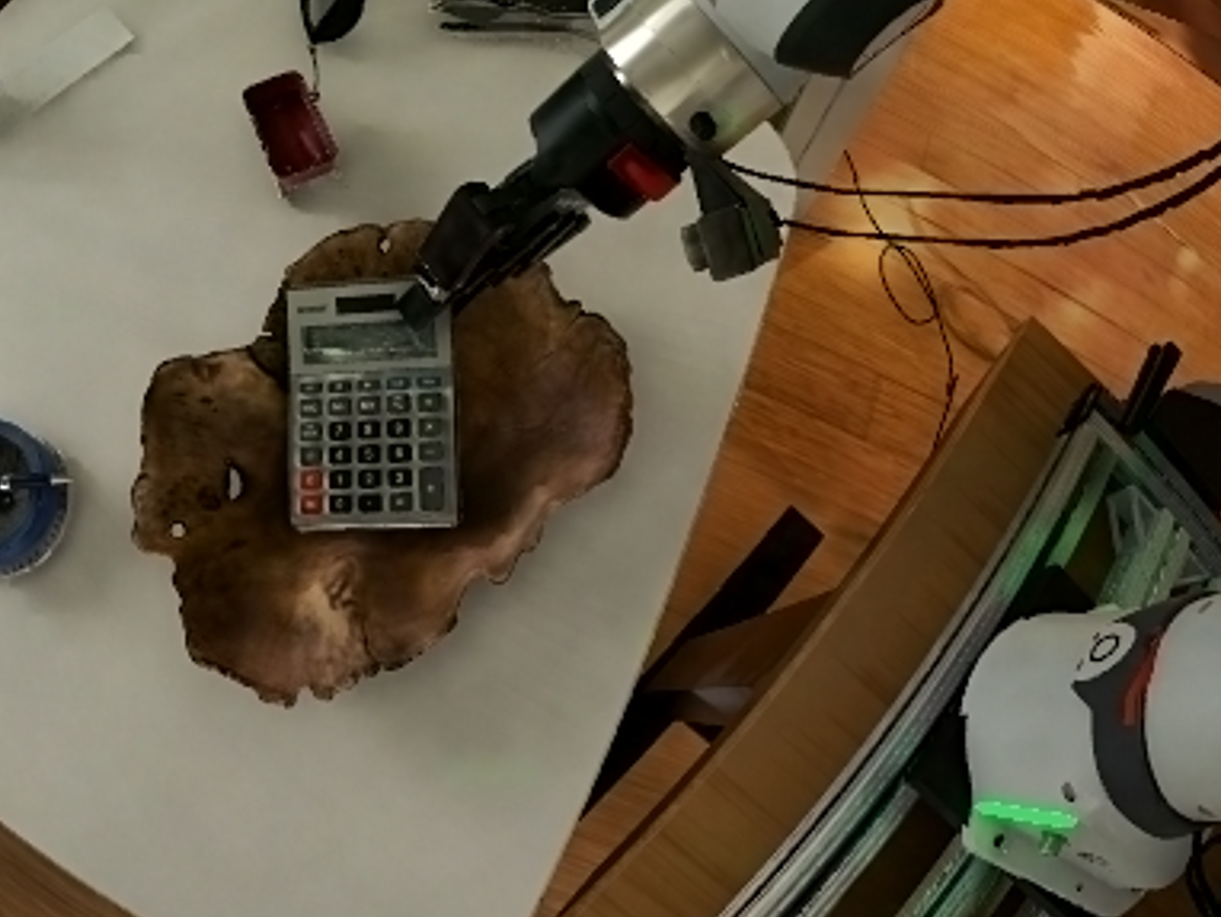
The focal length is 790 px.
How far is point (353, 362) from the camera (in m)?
0.451
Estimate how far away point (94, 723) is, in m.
0.403
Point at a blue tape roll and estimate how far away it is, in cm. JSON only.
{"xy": [20, 544], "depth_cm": 41.4}
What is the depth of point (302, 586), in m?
0.425
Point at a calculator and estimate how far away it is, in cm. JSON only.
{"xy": [356, 439], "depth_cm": 44.4}
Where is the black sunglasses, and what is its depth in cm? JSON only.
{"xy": [353, 1], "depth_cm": 61.2}
